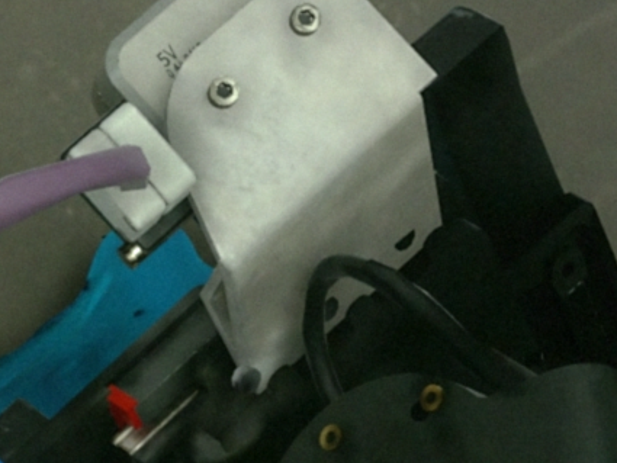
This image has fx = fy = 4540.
Q: how far pixel <296, 407> from pixel <333, 212>
A) 5 centimeters
B) 7 centimeters
A: A
Q: does pixel <436, 131> exceed 200 centimeters in distance from the camera
A) Yes
B) No
A: B
Q: Of pixel <125, 23> and pixel <333, 212>, is the latter farther from the camera?
A) Yes
B) No
A: B
Q: What distance separates pixel <279, 457> from the camera?
A) 8 centimeters
B) 83 centimeters
C) 17 centimeters
D) 38 centimeters
A: B
Q: Depth of pixel <270, 407> from the viewer?
A) 83 centimeters
B) 55 centimeters
A: A
Q: does pixel <296, 407> exceed 200 centimeters in distance from the camera
A) Yes
B) No
A: B
Q: Pixel <415, 215> is less than 120 centimeters from camera, true?
A) Yes
B) No
A: A
